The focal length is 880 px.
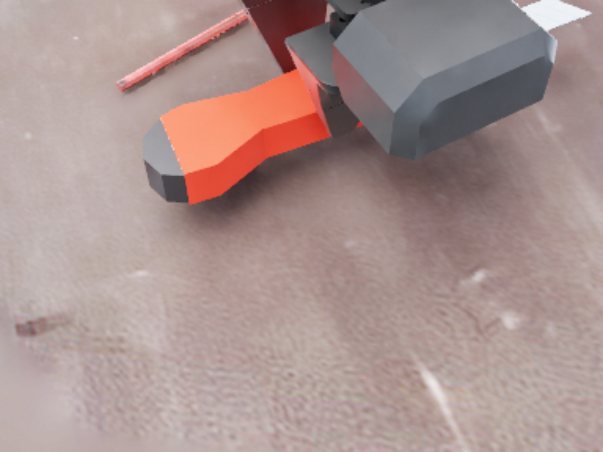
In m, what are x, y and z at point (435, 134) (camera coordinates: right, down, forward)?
(0.040, -0.027, 0.260)

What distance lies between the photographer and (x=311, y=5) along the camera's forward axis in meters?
0.355

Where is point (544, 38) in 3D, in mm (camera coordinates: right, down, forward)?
(73, -56, 261)

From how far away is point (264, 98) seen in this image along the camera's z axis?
362 millimetres

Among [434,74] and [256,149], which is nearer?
[434,74]

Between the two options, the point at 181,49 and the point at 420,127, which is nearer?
the point at 420,127

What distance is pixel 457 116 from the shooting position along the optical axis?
260 millimetres

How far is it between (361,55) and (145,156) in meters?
0.117

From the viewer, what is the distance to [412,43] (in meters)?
0.255

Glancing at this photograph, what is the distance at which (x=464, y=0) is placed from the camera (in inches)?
10.49

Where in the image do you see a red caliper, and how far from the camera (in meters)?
(189, 46), 0.435 meters

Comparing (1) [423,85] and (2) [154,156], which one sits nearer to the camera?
(1) [423,85]

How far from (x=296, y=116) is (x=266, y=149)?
0.062ft

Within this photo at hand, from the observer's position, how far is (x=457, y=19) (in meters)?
0.261

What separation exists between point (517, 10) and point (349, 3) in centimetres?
5.4

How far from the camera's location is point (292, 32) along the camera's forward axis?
35.8 cm

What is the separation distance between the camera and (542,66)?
265 mm
